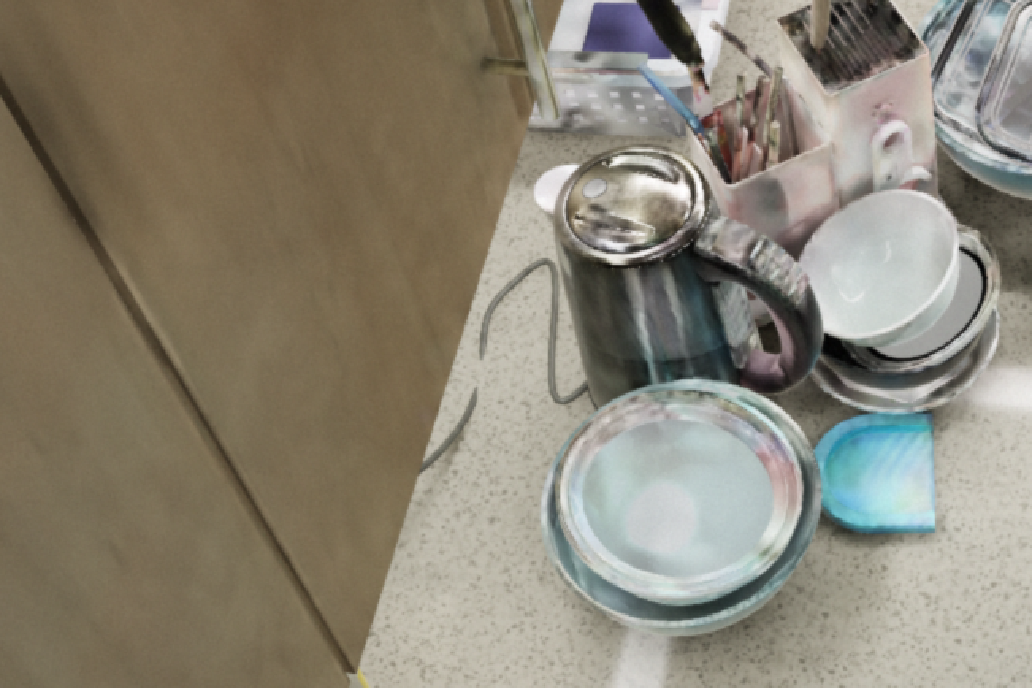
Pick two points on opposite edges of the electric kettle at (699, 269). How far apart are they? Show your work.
True size ≈ 18.0 cm
Edge pixels: (569, 307), (781, 246)
Size in the image = √((781 - 569)² + (307 - 246)²) = 221 px
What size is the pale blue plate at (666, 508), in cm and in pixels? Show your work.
True size ≈ 19.0 cm
Edge pixels: (554, 495), (800, 495)
Size in the image = 800 - 554 = 246 px
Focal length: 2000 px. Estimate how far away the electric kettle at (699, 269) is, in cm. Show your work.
Distance from the camera = focal length × true size / size in the image = 2000 × 18.0 / 221 = 162.9 cm
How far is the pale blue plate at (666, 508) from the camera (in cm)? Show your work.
Distance from the camera = focal length × true size / size in the image = 2000 × 19.0 / 246 = 154.5 cm
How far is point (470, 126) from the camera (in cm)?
105.6
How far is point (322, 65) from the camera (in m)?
0.859
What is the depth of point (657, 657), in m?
1.579
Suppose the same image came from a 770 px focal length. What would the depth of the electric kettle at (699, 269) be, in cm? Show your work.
Distance from the camera = focal length × true size / size in the image = 770 × 18.0 / 221 = 62.7 cm
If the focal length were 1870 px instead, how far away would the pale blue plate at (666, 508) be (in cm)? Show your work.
Distance from the camera = focal length × true size / size in the image = 1870 × 19.0 / 246 = 144.4 cm
